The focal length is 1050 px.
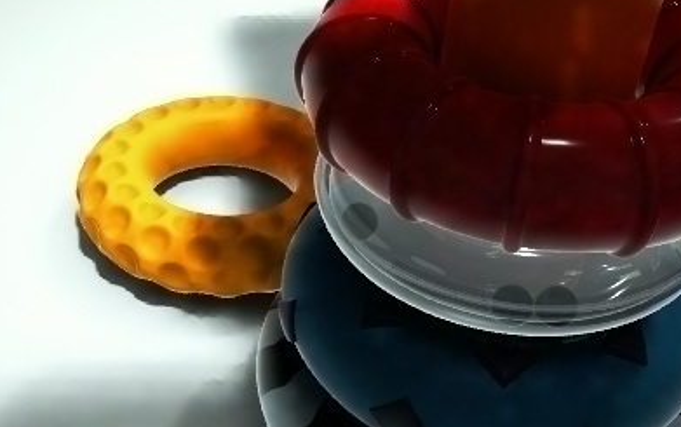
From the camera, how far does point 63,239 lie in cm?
31.1

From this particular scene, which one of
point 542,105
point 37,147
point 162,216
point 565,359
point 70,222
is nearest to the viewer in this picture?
point 542,105

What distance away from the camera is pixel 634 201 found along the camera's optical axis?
0.561 ft

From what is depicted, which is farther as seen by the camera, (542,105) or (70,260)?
(70,260)

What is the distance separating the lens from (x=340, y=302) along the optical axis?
0.224 meters

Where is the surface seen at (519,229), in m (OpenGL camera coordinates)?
(0.029, -0.002, -0.173)

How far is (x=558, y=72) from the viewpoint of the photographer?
0.189 m

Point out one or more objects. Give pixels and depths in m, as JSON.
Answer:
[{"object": "orange ring", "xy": [124, 154], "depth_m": 0.309}, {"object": "red ring", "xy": [422, 128], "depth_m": 0.176}]

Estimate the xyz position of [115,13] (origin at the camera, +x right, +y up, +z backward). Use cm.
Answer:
(-9.3, 8.3, -42.8)

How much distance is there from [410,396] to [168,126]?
14.7 cm

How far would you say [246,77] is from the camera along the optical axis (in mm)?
395

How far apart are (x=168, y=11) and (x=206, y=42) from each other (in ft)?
0.101

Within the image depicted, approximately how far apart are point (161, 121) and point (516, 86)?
0.159 meters

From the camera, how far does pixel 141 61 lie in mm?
398

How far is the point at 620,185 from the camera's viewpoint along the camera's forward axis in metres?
0.170

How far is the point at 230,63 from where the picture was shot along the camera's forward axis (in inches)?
15.85

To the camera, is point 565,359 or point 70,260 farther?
point 70,260

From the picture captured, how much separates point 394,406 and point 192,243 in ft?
0.305
